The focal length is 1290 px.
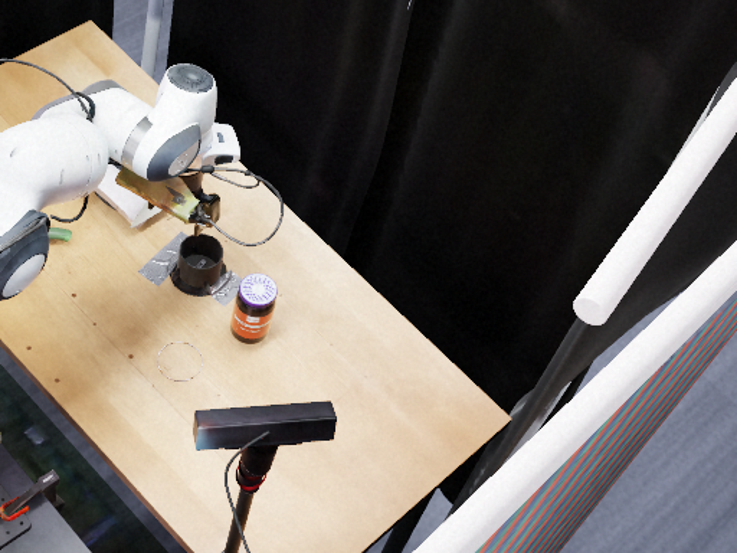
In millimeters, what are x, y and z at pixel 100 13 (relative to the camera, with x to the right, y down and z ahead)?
(-592, -579, 2844)

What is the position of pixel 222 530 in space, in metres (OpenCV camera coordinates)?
(-0.237, 0.412, 2.093)

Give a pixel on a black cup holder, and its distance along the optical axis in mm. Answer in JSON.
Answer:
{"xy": [180, 251], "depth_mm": 2305}

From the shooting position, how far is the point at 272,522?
2118 millimetres

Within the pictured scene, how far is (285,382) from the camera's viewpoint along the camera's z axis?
2.272 m

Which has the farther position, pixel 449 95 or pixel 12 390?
pixel 12 390

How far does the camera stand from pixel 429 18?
246.1cm

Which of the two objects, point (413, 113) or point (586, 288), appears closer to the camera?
point (586, 288)

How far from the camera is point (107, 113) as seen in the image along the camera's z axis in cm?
186.2

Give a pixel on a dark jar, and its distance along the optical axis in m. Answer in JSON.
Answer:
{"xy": [255, 321], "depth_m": 2.233}

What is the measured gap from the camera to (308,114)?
2.747 m

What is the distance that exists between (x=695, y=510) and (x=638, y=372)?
2.556m

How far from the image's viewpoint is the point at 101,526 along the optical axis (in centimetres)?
295.9

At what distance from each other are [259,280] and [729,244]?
2.651ft

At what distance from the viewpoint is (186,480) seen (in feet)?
6.989

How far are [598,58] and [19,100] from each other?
113.8 centimetres

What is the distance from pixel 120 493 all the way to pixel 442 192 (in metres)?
1.084

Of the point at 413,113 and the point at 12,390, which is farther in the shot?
the point at 12,390

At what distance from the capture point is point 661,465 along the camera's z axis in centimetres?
334.4
